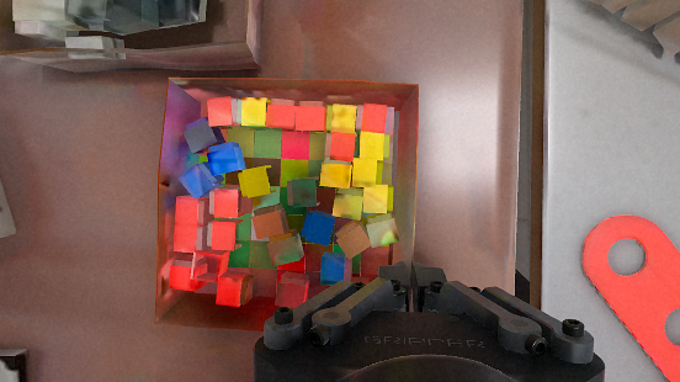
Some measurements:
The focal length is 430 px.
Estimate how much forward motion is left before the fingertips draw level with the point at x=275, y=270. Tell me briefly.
I'd say 0.7 cm.
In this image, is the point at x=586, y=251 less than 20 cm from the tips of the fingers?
Yep
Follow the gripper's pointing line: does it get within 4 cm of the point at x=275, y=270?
Nope
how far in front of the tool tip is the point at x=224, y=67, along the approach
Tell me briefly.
Estimated 2.0 cm.
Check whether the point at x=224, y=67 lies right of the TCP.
Nope
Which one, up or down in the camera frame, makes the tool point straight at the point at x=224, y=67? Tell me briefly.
Up, as the camera sees it.
